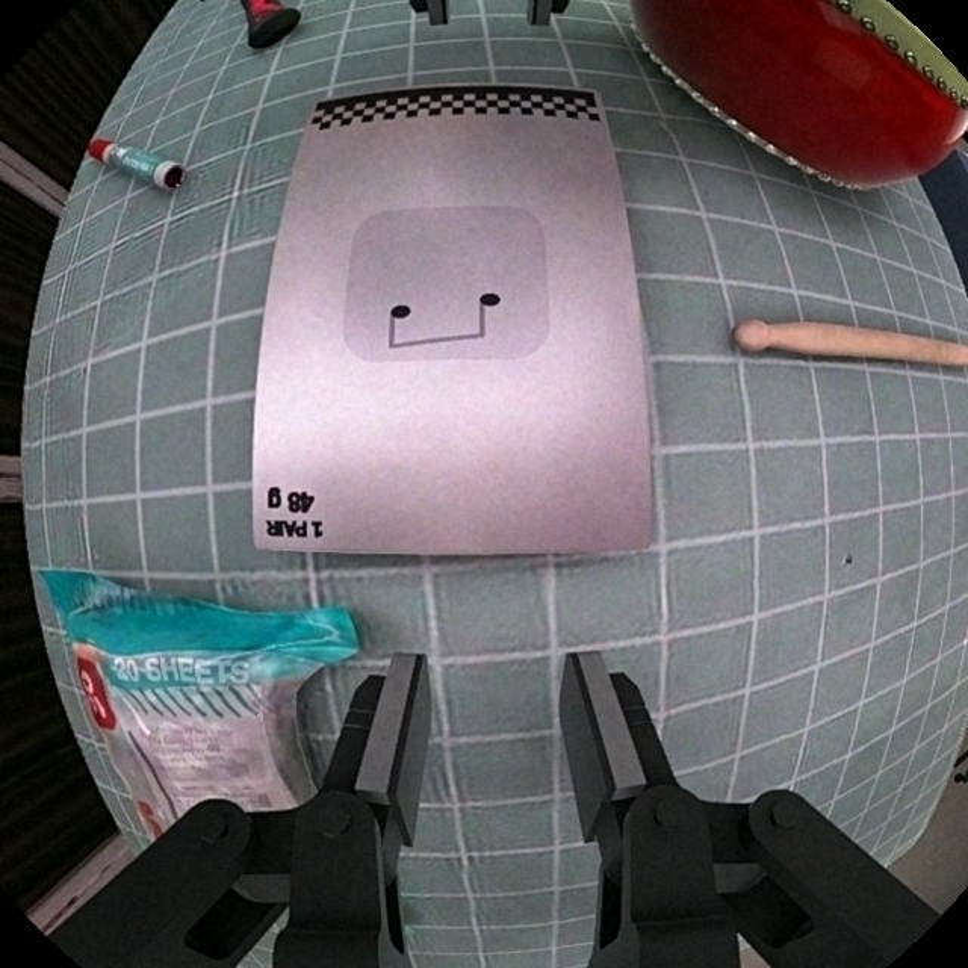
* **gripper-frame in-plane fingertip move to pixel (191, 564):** 0.133 m left; 0.014 m down
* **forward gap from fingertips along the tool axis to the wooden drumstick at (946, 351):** 0.102 m
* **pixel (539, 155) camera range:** 0.116 m
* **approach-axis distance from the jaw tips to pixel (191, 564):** 0.074 m
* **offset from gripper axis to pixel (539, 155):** 0.016 m right; 0.139 m up
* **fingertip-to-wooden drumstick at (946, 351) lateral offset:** 0.283 m right
